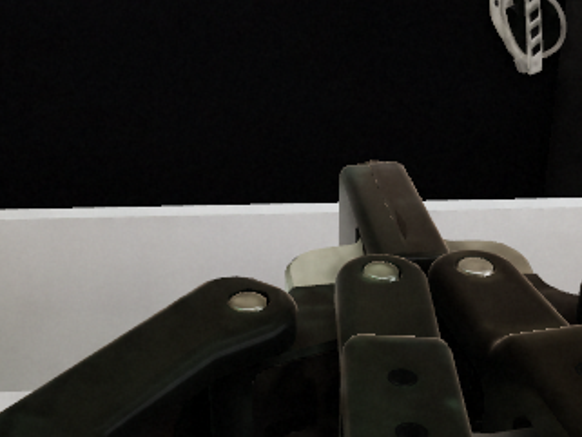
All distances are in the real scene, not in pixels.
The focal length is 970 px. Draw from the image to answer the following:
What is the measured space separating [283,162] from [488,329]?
60.1 centimetres

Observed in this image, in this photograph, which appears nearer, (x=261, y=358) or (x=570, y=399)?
(x=570, y=399)

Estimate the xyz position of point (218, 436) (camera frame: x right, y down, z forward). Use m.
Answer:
(-0.010, 0.029, 0.126)

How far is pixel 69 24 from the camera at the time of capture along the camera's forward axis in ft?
2.193

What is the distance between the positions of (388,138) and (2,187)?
28.4 centimetres

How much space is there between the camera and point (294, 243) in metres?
0.484

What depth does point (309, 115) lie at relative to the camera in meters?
0.703

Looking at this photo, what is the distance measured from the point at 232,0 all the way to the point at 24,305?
11.41 inches

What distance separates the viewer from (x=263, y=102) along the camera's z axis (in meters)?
0.697

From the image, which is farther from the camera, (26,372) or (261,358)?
(26,372)

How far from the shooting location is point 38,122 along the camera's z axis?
688 millimetres

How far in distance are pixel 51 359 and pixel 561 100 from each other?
40.9cm

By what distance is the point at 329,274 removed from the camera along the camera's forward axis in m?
0.140

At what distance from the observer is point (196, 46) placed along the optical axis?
681mm

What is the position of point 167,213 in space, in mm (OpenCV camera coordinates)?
(-61, -3, 474)

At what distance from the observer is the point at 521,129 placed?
0.720 m
